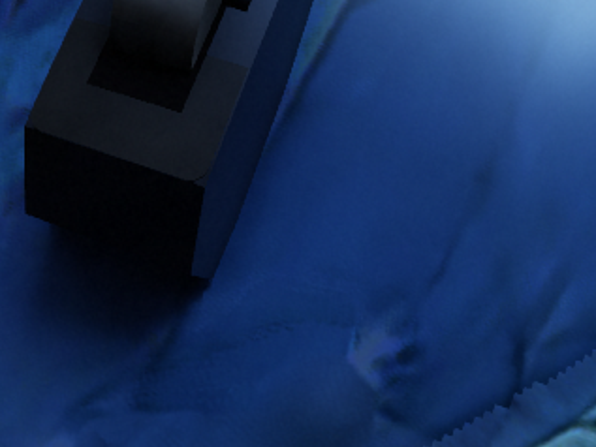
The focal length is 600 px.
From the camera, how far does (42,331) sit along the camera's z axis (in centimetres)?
16.1

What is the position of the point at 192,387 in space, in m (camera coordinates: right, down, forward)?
(-0.029, 0.046, 0.162)

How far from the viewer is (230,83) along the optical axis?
12.3cm

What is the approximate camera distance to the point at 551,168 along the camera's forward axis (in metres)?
0.175

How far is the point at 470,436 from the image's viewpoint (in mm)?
161

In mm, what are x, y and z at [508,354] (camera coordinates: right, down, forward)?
(63, 38, 169)

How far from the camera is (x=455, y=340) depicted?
16.8cm

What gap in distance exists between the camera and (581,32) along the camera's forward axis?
0.181 m

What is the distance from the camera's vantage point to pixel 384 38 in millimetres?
176

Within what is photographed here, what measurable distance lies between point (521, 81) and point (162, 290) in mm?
126

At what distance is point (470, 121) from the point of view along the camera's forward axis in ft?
0.575

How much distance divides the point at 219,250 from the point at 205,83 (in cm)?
5.1

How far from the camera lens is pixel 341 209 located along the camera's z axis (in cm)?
17.0

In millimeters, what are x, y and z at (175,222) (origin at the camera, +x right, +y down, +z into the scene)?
(-26, 0, 127)
